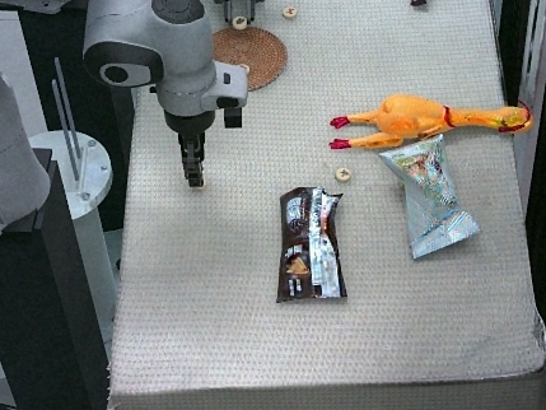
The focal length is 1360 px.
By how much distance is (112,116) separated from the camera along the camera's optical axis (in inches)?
103.49

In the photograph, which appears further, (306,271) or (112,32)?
(306,271)

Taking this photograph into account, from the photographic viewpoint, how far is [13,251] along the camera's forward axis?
2147 millimetres

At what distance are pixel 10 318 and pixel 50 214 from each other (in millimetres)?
241

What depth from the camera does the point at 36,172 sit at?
6.881 ft

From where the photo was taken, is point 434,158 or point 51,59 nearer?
point 434,158

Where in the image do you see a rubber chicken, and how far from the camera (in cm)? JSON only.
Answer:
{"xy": [407, 108], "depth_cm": 213.4}

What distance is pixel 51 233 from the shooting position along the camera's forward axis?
7.102ft

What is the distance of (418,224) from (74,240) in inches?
24.58

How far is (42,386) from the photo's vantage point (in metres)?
2.452

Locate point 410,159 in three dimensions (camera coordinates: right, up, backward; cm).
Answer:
(20.8, 6.8, -205.8)

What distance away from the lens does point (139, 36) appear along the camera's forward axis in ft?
6.060

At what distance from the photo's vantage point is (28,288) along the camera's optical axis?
2221 mm

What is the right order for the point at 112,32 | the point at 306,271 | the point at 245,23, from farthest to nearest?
the point at 245,23 → the point at 306,271 → the point at 112,32

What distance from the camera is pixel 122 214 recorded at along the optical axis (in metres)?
2.859

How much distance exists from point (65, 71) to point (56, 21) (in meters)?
0.127

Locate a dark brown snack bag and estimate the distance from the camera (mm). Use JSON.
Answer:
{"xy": [307, 223], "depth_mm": 2036}

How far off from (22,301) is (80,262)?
0.515 ft

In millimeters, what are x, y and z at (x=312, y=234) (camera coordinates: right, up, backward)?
(58, -44, -2008)
